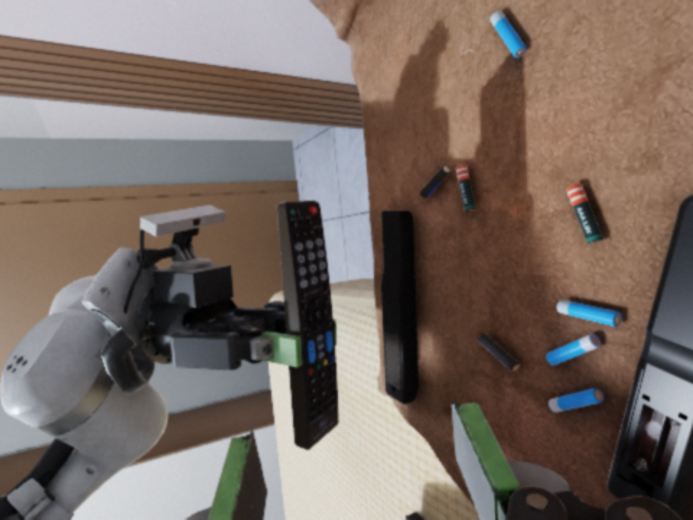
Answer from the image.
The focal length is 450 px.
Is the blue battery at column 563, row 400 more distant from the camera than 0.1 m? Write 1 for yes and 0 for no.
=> 1
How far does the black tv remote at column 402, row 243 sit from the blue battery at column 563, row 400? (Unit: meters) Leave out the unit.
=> 0.226
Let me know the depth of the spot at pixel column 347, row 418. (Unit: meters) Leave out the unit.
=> 0.892
